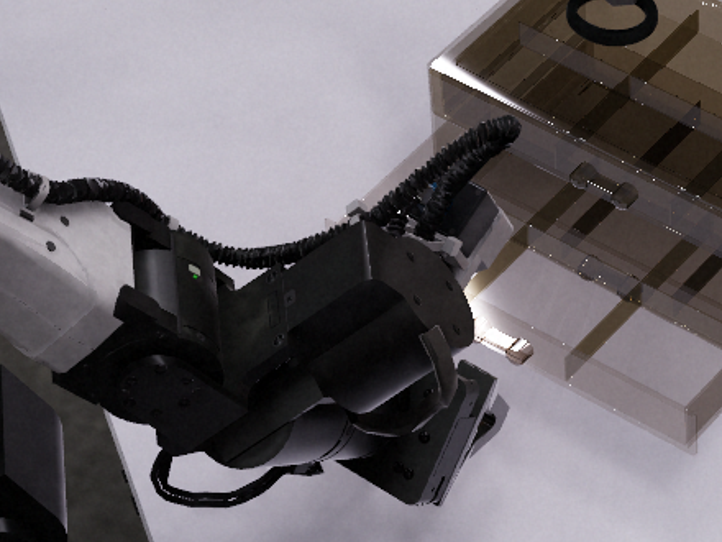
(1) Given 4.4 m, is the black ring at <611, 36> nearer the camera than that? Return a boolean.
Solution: True
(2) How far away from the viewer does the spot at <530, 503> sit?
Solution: Approx. 1.7 m.
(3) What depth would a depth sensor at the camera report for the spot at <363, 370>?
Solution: Approx. 1.5 m.
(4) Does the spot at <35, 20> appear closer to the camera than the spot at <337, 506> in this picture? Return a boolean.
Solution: False
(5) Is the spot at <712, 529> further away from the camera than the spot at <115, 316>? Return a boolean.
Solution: True
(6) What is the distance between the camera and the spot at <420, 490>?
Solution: Approx. 1.6 m.
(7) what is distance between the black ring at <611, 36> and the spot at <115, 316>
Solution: Approx. 0.4 m.
